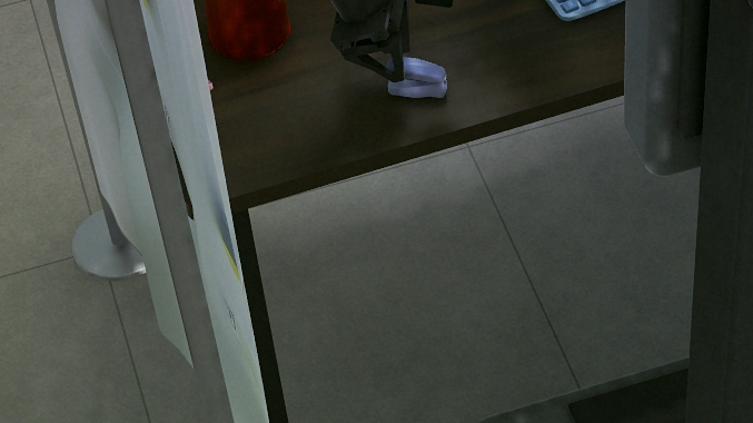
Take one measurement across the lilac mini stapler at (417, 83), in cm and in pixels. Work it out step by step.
True span ~ 4.5 cm
Endpoints: (415, 97), (421, 60)
Apparent span = sqrt((421 - 415)**2 + (97 - 60)**2) = 37 px
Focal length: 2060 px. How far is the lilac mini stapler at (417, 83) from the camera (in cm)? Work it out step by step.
Depth = focal length * true span / apparent span = 2060 * 4.5 / 37 = 250.5 cm
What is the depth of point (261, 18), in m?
2.347
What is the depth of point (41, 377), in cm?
302.8
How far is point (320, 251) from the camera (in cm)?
315.6
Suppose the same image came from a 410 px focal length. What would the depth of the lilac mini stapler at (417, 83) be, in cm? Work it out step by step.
Depth = focal length * true span / apparent span = 410 * 4.5 / 37 = 49.9 cm
